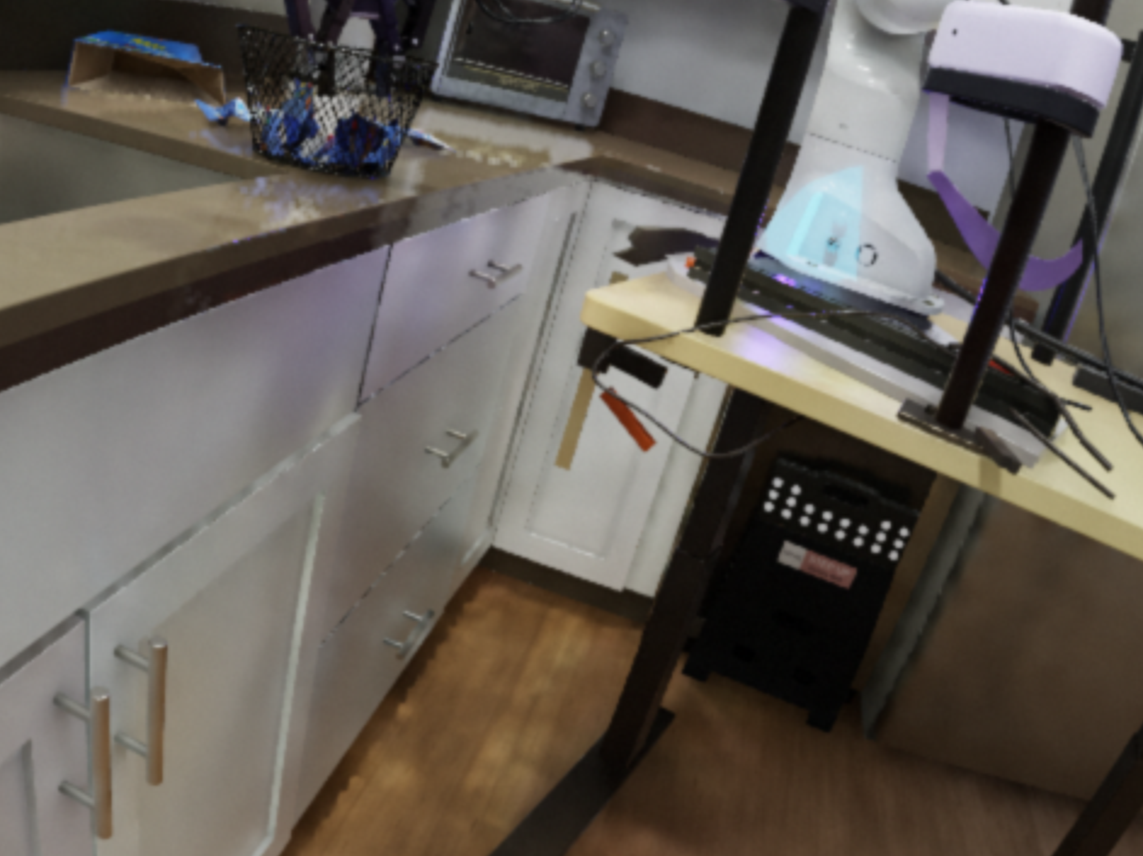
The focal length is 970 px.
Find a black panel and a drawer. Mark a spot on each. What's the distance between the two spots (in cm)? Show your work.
Black panel: pixel (797, 554), depth: about 172.8 cm
Drawer: pixel (350, 692), depth: about 119.5 cm
Difference in the image plane: about 70.5 cm
Depth difference = 172.8 - 119.5 = 53.3 cm
Total distance = sqrt(difference in the image plane^2 + depth difference^2) = sqrt(70.5^2 + 53.3^2) = 88.4 cm
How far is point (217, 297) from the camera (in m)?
0.538
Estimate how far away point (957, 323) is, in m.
1.318
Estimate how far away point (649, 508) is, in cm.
183.7
